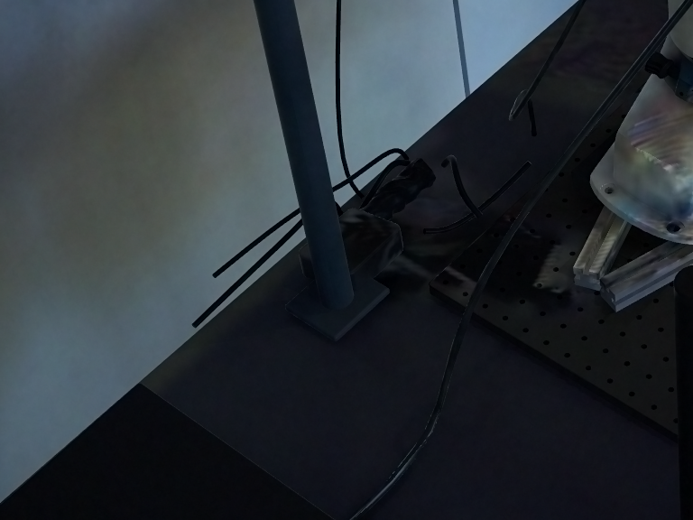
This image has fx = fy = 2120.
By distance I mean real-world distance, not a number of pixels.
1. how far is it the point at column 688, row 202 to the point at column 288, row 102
About 1.3 ft.
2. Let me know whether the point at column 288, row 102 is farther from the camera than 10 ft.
No.
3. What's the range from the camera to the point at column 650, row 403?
About 6.4 ft.
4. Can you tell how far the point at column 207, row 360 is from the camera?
About 6.8 ft.
